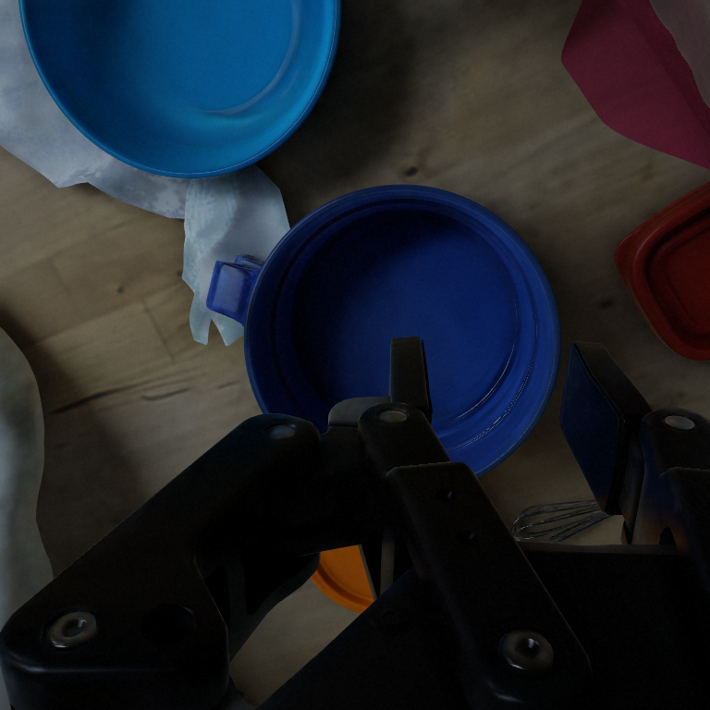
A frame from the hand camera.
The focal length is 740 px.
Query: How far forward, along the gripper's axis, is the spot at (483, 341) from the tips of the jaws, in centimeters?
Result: About 11.7 centimeters
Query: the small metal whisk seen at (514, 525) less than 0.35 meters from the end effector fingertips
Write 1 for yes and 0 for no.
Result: 1
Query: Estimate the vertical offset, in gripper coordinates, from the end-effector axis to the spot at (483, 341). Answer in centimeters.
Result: 3.7 centimeters down
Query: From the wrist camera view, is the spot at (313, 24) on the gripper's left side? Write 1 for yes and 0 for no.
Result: 1
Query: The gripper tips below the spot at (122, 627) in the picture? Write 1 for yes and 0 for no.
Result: 0
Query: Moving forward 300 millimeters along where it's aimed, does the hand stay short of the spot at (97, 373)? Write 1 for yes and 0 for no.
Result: 0
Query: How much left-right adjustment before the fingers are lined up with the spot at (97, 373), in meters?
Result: 0.159 meters left
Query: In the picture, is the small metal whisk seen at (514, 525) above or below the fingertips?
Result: Below
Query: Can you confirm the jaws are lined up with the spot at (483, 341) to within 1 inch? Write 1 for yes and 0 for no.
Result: 0
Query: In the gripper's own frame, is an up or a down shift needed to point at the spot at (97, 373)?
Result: Down
